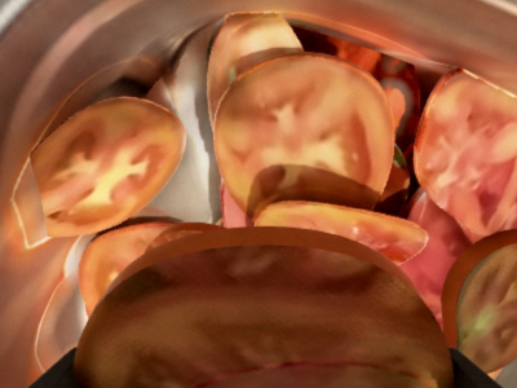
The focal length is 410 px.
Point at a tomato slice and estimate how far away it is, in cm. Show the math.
Position in the image: (82, 184)
Edges: (36, 182), (185, 144)
Apparent span = √((185 - 36)² + (182 - 144)²) = 154 px
Real span ≈ 6.3 cm
Distance from the camera = focal length · real span / apparent span = 410 · 6.3 / 154 = 16.8 cm
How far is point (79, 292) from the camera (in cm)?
21.1
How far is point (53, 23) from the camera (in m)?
0.10
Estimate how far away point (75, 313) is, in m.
0.21
